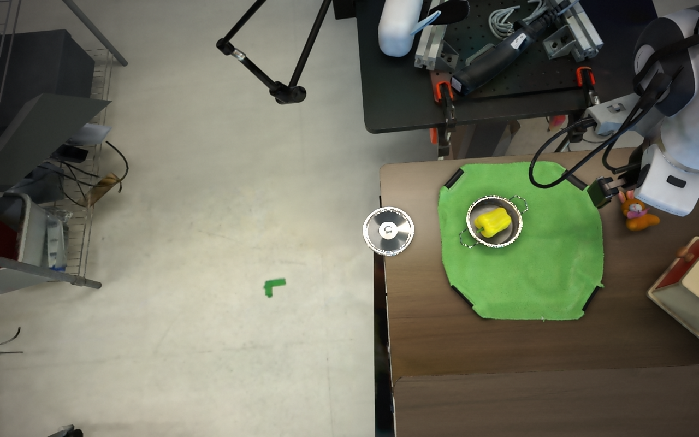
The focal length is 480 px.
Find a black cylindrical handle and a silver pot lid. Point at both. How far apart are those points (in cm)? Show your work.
Black cylindrical handle: pixel (492, 54), depth ~ 88.6 cm
Silver pot lid: pixel (384, 235), depth ~ 90.3 cm
Gap across the image ~ 39.1 cm
Depth gap = 90.3 - 88.6 = 1.7 cm
Distance = sqrt(gap across the image**2 + depth gap**2) = sqrt(39.1**2 + 1.7**2) = 39.1 cm
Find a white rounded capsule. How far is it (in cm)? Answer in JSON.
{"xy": [403, 21], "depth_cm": 89.0}
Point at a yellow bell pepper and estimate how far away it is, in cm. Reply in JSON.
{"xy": [493, 222], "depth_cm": 84.9}
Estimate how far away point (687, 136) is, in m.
0.537
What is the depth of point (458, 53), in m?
0.951
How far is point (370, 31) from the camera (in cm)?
99.8
